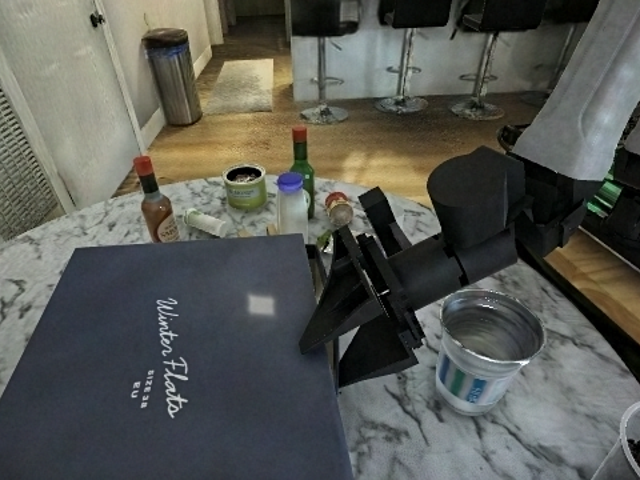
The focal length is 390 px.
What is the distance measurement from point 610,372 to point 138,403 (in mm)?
533

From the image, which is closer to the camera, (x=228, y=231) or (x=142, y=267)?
(x=142, y=267)

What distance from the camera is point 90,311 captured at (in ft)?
1.241

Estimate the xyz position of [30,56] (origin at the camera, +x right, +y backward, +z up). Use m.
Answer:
(-1.232, -1.597, 0.777)

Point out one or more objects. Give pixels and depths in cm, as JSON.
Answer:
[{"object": "open green tin can", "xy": [240, 184], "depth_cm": 75.0}, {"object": "brown hot sauce bottle", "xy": [155, 222], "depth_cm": 62.6}, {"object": "silver cup", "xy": [482, 348], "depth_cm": 47.7}]

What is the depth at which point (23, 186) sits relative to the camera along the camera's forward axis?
1367mm

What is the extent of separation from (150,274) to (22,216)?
1256mm

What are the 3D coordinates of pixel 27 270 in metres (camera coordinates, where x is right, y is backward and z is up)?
(-0.505, -0.649, -0.052)

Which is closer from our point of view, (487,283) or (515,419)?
(515,419)

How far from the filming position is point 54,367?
32.9 centimetres

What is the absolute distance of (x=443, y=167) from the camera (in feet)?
1.083

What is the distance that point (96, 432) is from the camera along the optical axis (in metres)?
0.285

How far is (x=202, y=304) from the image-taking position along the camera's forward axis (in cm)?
38.6

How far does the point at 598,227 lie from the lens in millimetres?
576

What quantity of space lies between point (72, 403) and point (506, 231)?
0.387m

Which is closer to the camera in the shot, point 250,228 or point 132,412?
point 132,412

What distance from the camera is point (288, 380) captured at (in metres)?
0.318

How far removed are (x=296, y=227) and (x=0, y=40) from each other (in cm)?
161.1
